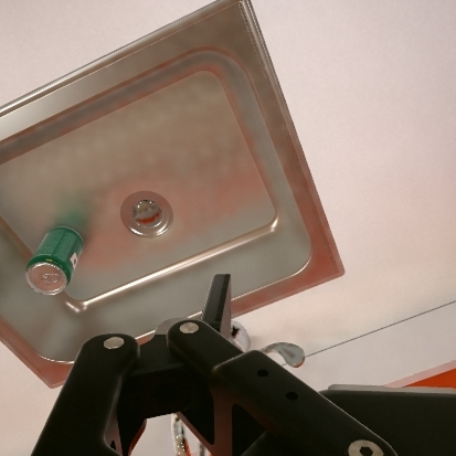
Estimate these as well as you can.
> Figure out if the end effector must move up or down in its own image frame to point at the spot at (288, 32).
Head up to aim at the spot at (288, 32).
> Is the spot at (393, 184) left or right of the gripper, and by how much?
That's 126 mm right.
> Give the lateral move that would center the gripper on the spot at (40, 53).
For the spot at (40, 53): 254 mm left.
> How far ahead of the fingertips is the spot at (393, 184), measured along the gripper's pointing direction?
394 mm ahead.
> Should the end effector go left or right so it's aligned with the spot at (288, 32)?
Pretty sure it's left.
